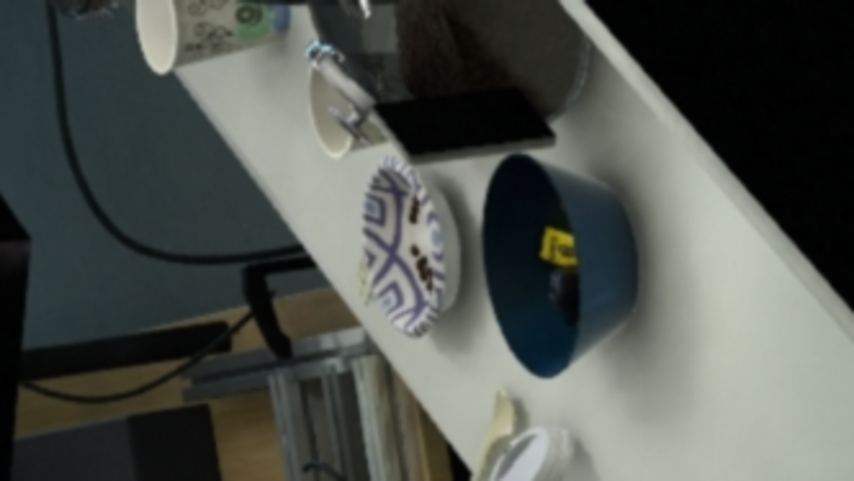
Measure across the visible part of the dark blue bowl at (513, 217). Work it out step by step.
Actual size ≈ 15.4 cm
Edges: (548, 162), (573, 362)
Size in the image = sqrt((573 - 548)^2 + (362 - 162)^2) = 202 px
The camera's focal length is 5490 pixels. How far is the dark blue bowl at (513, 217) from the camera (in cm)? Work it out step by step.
Depth = focal length * actual size / size in the image = 5490 * 15.4 / 202 = 418.5 cm
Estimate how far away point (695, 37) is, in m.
3.99
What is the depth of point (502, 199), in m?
4.29
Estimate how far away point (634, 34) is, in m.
3.98
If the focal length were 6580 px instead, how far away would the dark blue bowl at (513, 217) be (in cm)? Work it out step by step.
Depth = focal length * actual size / size in the image = 6580 * 15.4 / 202 = 501.6 cm
